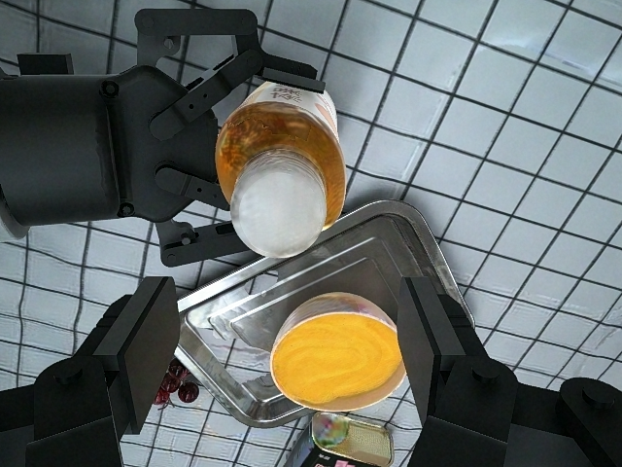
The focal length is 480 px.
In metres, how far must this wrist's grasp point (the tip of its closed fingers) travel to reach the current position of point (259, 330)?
0.323

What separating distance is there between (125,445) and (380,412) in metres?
0.282

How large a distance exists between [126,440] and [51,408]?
0.505m

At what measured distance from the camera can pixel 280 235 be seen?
0.187 meters

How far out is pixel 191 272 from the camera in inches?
16.41

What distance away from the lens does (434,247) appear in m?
0.391

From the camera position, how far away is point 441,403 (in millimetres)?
85

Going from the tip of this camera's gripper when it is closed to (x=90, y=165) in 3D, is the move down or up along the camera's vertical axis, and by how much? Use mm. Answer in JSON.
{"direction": "up", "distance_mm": 52}

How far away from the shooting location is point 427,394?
4.14 inches

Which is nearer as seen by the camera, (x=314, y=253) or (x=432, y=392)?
(x=432, y=392)

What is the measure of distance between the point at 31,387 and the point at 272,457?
0.501 m

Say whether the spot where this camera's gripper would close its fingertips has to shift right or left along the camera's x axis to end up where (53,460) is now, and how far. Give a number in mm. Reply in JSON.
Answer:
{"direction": "left", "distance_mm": 30}

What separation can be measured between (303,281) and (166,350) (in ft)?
0.977

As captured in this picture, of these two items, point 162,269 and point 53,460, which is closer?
point 53,460

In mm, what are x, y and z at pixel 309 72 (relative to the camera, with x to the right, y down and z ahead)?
(-1, -90, 266)

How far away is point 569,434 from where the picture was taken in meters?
0.085

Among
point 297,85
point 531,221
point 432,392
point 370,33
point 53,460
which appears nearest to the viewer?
point 53,460

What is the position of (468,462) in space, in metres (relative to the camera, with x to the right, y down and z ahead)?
(0.022, 0.032, 0.068)

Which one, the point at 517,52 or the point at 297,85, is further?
the point at 517,52

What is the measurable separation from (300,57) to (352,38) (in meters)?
0.037

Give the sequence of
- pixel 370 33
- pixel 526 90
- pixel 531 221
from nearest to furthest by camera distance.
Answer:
pixel 370 33 → pixel 526 90 → pixel 531 221

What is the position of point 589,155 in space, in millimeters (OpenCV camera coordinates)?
(219, -61, 375)

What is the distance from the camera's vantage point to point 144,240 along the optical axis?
0.400 metres

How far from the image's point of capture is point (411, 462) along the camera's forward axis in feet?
0.222

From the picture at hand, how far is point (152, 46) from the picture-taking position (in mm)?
239

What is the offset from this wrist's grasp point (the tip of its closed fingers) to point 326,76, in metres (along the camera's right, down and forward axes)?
(0.017, -0.132, 0.202)

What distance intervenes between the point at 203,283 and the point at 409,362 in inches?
12.72
